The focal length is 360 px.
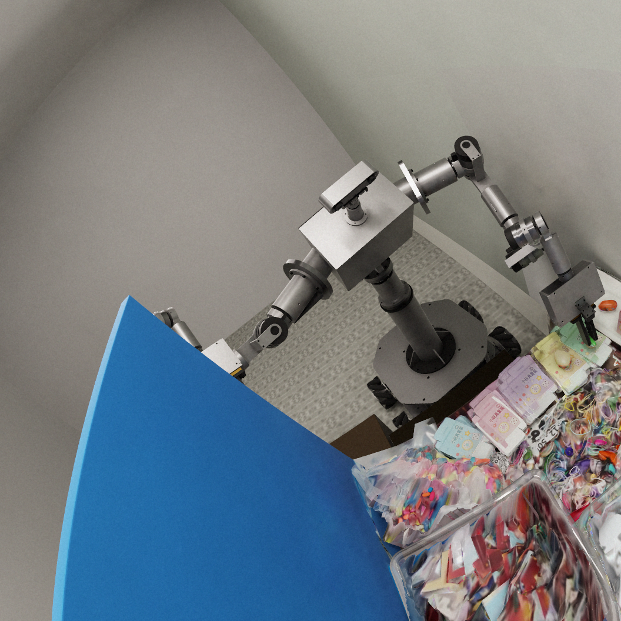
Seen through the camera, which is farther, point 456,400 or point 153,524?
point 456,400

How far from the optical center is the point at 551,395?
69.4cm

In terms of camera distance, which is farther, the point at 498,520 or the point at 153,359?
the point at 498,520

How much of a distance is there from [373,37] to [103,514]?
57.17 inches

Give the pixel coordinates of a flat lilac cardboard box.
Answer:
(532, 377)

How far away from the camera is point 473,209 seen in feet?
4.81

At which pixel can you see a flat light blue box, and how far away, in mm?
(454, 436), 795 mm

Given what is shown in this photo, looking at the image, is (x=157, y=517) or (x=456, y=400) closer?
(x=157, y=517)

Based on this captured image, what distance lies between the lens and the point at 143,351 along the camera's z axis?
450mm

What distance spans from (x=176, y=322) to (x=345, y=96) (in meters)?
1.66

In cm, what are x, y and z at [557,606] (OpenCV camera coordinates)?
(42.3, 48.8, 35.7)

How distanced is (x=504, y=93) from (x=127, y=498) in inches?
42.57

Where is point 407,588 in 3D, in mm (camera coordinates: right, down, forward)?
(199, 542, 544)

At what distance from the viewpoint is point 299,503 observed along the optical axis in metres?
0.52

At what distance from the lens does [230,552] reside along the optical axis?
32.8 centimetres

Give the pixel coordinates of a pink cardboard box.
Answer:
[504, 424]

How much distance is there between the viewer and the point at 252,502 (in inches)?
16.88

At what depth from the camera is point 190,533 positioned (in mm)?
304

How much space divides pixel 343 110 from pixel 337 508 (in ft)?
7.17

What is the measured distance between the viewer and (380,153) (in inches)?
83.13
